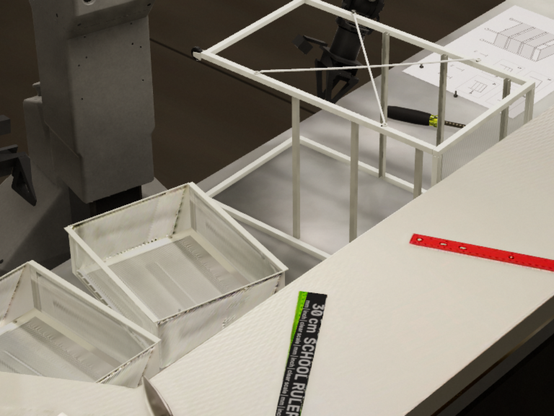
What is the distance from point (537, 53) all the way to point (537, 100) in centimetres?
20.3

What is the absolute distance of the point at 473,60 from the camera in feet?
9.55

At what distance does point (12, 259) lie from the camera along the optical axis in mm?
3608

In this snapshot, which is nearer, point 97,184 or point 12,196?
point 97,184

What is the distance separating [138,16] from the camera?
10.642ft

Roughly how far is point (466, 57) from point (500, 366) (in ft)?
1.83

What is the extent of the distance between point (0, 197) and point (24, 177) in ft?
3.52

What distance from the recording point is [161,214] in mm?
3016

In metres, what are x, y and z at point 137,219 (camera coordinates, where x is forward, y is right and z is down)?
(2.988, -0.252, 0.020)

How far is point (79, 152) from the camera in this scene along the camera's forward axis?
3.34 m

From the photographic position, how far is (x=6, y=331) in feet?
9.27

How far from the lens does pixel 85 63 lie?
3.24 meters

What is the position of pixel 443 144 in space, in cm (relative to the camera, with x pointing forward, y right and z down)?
(268.7, 27.2, -10.4)

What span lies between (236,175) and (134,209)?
29.3cm

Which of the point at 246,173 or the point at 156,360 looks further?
the point at 246,173

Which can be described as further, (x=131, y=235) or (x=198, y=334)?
(x=131, y=235)

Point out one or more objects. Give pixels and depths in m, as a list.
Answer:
- school ruler (309, 328): 2.312 m
- red ruler (542, 264): 2.431 m

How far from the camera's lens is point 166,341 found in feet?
8.92
